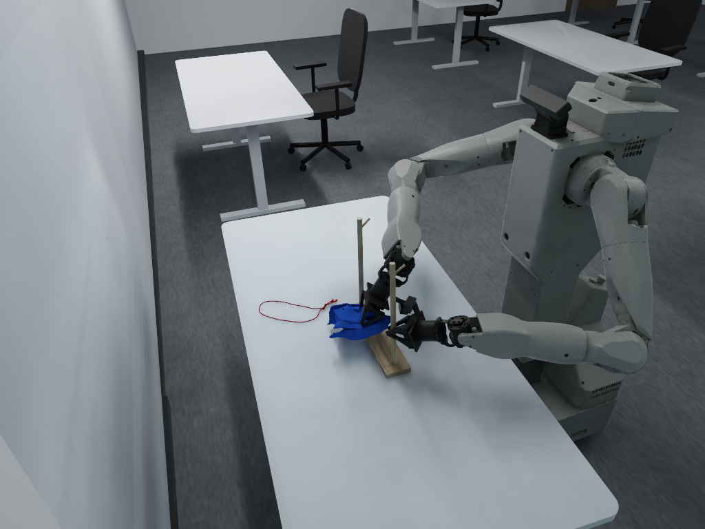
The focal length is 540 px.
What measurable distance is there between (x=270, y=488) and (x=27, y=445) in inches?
55.27

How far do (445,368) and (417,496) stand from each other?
0.426 metres

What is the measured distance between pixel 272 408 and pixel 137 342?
33.20 inches

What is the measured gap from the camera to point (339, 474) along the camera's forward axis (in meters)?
1.328

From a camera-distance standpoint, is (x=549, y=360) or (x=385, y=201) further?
(x=385, y=201)

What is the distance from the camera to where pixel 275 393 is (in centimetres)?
154.0

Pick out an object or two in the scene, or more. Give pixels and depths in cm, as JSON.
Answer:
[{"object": "blue towel", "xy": [345, 315], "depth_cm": 158.7}]

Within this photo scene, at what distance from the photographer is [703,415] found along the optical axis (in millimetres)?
2329

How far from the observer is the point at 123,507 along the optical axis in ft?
4.358

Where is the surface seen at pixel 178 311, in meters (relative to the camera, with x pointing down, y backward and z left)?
(0.260, -2.968, 0.958)

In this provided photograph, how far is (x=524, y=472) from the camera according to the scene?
1320mm

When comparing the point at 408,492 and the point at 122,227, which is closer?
the point at 408,492

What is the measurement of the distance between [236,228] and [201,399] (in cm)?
81.8

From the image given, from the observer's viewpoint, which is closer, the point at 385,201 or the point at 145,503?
the point at 145,503

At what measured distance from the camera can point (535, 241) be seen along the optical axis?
1.674m

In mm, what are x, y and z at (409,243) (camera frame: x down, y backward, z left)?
(-60, -1531, -161)

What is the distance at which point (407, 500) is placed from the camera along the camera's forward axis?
126.9 cm

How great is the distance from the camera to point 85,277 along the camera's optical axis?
1455mm
